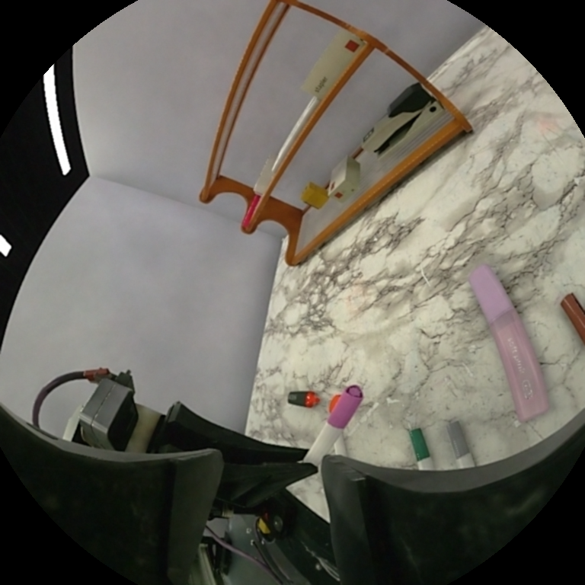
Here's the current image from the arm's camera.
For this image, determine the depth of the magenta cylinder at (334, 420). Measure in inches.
4.9 in.
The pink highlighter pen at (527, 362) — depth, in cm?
8.5 cm.
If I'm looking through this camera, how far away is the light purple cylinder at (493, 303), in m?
0.121 m.
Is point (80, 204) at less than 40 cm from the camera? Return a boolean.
False
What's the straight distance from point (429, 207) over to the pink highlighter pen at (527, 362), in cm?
20.7 cm.
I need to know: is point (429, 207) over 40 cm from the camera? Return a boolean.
False
